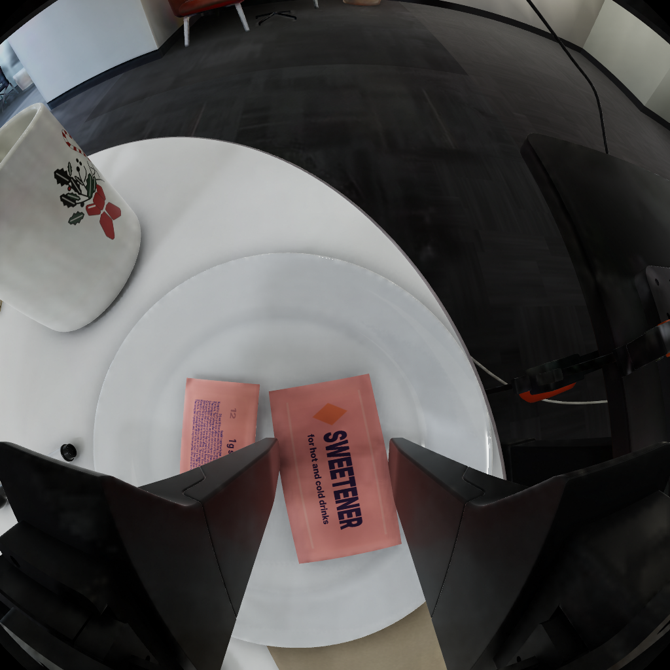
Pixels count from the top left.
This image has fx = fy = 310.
At what distance from the camera does the point at (402, 511) appear? Use a full sentence. -> From the viewpoint of this photo, the point at (402, 511) is 0.075 m away.
what depth is the pink packet at (326, 440) at
Use a full sentence. -> From the lens, the pink packet at (326, 440) is about 0.099 m away.
In this picture, how far from the camera is the point at (390, 494)? Use a full sentence. -> The z-distance from the camera to the point at (390, 494) is 0.093 m.
